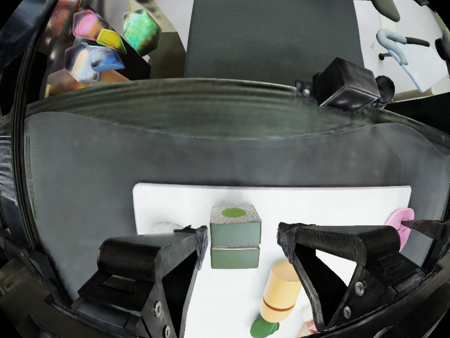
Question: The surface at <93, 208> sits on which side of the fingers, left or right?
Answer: Looks like left.

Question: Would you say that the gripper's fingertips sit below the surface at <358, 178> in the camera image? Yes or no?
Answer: Yes.

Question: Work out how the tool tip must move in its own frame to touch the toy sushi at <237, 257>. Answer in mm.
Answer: Shift 2 millimetres to the left, 29 millimetres down and 7 millimetres forward.

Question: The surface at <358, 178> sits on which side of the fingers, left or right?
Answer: Looks like right.

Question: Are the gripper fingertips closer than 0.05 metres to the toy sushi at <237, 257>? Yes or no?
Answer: Yes.

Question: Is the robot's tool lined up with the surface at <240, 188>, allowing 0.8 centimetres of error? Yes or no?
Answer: No.

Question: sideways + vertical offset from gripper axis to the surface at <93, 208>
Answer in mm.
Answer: The alignment correction needed for the surface at <93, 208> in the gripper's frame is 162 millimetres to the left and 11 millimetres down.

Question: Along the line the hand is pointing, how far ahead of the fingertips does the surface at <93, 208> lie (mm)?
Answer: Around 48 millimetres to go.

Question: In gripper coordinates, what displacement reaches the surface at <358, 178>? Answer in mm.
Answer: Measured from the fingertips in the tool frame, the surface at <358, 178> lies 138 millimetres to the right, 24 millimetres up and 52 millimetres forward.

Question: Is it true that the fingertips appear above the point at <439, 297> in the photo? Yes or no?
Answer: Yes.

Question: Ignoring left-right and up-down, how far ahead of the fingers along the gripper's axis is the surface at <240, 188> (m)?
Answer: Approx. 0.045 metres.

